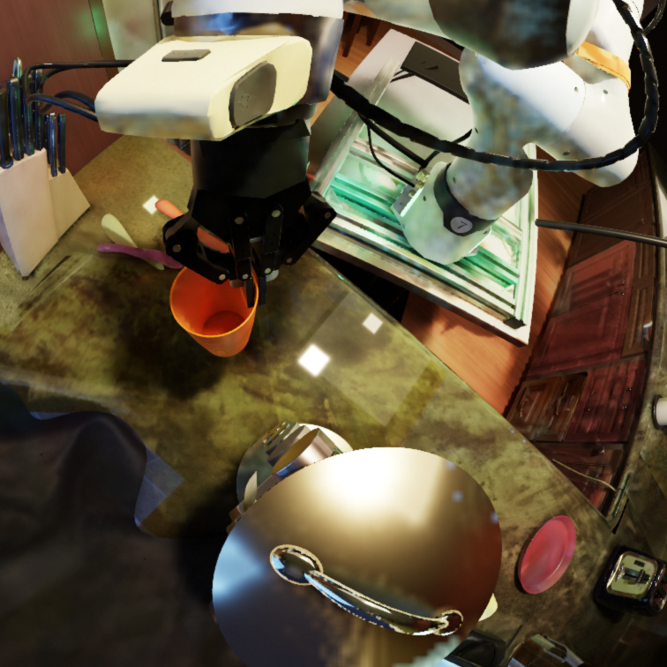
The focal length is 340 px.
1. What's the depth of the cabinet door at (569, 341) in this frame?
139.4cm
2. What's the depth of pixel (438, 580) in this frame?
15.4cm
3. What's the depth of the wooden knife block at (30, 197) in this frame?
33.2cm
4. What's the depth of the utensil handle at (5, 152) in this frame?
24.5cm
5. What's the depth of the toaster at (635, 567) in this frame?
47.6cm
